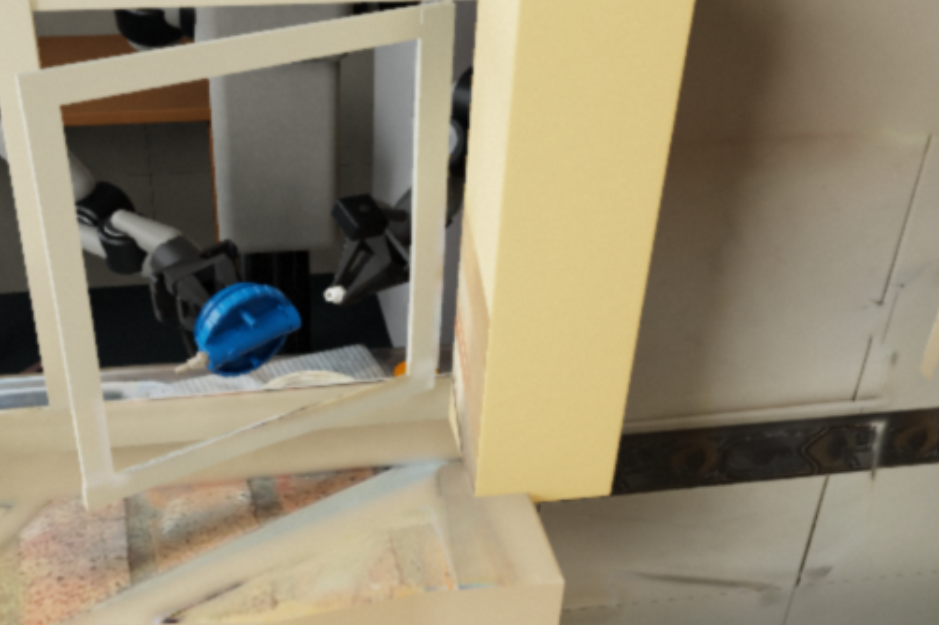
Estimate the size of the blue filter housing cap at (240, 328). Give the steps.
Real size: about 10.0 cm
Edge pixels: (209, 360), (278, 290)
Apparent size = sqrt((278 - 209)^2 + (360 - 290)^2) = 98 px
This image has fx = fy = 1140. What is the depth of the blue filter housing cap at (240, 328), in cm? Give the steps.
Distance from the camera = focal length * real size / apparent size = 1140 * 10.0 / 98 = 116.3 cm
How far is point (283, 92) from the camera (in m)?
1.478
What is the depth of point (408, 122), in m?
2.637
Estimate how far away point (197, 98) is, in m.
2.595
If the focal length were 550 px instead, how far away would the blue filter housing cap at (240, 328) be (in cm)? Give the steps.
Distance from the camera = focal length * real size / apparent size = 550 * 10.0 / 98 = 56.1 cm
